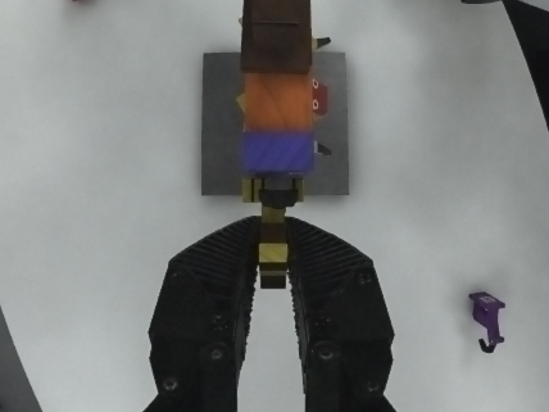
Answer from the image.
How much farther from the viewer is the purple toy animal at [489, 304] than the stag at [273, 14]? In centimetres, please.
Approx. 25.2 centimetres.
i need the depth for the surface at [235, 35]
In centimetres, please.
Approx. 35.7 centimetres.
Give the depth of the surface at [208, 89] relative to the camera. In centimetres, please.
Approx. 34.3 centimetres.
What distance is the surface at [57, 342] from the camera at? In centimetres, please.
Approx. 36.8 centimetres.
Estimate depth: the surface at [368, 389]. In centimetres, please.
Approx. 9.5 centimetres.
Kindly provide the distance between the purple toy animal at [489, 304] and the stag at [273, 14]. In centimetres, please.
Approx. 33.9 centimetres.
